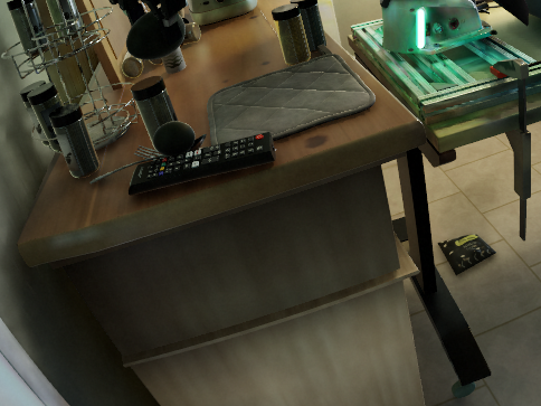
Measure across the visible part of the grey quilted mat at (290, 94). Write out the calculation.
Actual span ≈ 21.1 cm
Edge pixels: (209, 122), (355, 73)
Span in the image = √((355 − 209)² + (122 − 73)²) = 154 px
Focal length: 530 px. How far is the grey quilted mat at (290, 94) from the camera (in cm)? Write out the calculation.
Distance = focal length × actual span ÷ span in the image = 530 × 21.1 ÷ 154 = 72.6 cm
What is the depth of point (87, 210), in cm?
56.8
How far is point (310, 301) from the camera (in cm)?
73.2
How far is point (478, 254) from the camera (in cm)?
156.6
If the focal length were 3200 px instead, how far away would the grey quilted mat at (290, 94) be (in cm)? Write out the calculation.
Distance = focal length × actual span ÷ span in the image = 3200 × 21.1 ÷ 154 = 438.4 cm
